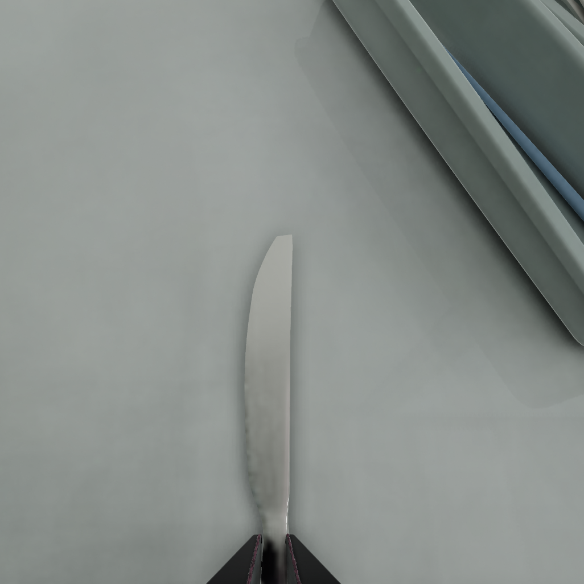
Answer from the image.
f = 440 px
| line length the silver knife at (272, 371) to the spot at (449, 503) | 8.5 cm |
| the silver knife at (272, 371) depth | 16.7 cm |
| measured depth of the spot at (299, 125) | 27.1 cm |
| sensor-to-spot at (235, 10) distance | 32.6 cm |
